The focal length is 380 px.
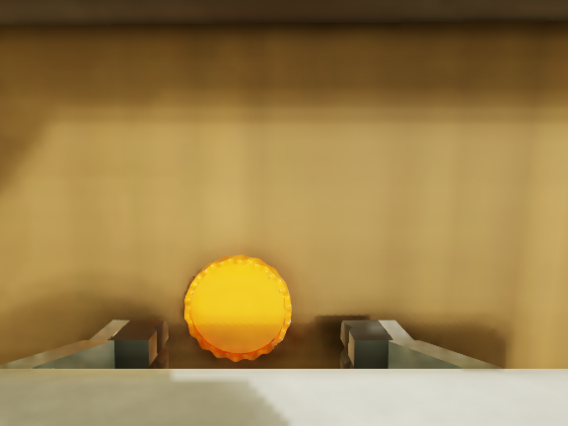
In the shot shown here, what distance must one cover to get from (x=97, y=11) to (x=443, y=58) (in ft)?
0.306

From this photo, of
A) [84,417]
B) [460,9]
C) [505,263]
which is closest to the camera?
[84,417]

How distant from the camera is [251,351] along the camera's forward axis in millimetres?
118

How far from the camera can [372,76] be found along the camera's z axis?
4.31 inches

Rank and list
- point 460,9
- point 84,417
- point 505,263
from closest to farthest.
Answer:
point 84,417 → point 460,9 → point 505,263

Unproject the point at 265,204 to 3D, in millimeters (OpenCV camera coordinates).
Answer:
(-6, -2, 115)

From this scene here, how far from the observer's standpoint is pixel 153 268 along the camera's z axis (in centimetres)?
11.8

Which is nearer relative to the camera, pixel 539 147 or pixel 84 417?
pixel 84 417

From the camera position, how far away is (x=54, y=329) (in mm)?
121

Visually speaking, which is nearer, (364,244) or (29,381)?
(29,381)

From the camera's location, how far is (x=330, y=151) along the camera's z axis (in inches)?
4.44

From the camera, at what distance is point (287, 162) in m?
0.113

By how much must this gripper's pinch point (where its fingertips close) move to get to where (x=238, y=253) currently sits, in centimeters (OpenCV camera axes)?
(-0.6, -2.6, 0.6)

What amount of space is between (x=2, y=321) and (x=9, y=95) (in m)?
0.071

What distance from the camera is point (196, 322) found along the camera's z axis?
0.381ft

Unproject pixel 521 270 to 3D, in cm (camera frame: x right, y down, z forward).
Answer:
(7.2, 1.7, 11.9)

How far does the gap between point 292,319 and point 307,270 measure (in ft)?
0.054

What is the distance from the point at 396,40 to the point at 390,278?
69mm

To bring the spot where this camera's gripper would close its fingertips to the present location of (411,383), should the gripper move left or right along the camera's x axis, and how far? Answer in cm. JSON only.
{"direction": "right", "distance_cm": 2.6}

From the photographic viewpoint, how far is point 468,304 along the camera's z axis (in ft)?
0.396

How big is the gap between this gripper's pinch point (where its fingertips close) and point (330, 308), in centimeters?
2.6

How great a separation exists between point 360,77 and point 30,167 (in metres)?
0.101

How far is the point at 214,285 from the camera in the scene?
0.375 ft

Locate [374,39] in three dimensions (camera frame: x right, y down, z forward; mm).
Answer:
(25, -48, 108)

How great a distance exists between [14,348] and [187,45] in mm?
110
